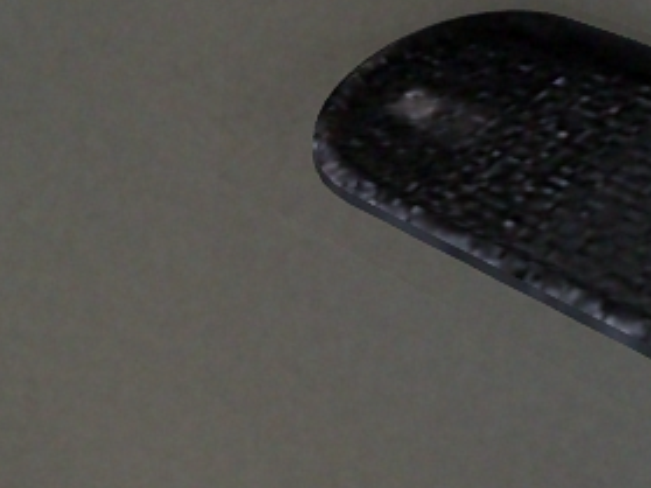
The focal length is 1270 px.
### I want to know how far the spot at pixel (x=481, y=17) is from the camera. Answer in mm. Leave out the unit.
250

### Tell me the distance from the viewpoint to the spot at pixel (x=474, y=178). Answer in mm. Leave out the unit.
218

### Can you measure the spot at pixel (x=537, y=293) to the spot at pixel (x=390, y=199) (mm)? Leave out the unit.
33

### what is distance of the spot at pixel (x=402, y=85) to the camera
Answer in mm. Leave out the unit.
240

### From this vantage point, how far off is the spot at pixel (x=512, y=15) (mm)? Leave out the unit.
249

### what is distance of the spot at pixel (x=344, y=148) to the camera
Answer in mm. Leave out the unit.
228

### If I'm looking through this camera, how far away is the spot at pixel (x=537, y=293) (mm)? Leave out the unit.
196

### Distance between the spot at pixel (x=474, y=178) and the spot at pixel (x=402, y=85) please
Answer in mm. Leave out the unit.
32

